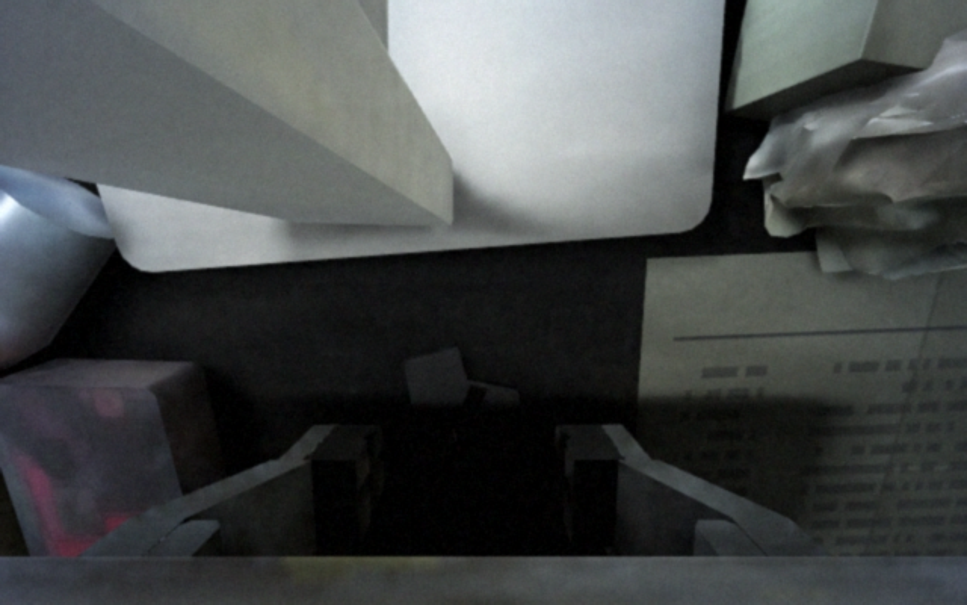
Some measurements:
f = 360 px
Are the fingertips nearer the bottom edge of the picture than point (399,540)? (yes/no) no
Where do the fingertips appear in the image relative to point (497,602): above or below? above
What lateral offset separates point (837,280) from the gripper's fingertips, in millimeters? right by 89
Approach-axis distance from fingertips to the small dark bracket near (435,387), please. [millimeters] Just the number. 6
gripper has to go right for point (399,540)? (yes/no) no
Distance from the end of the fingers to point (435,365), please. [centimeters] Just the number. 2
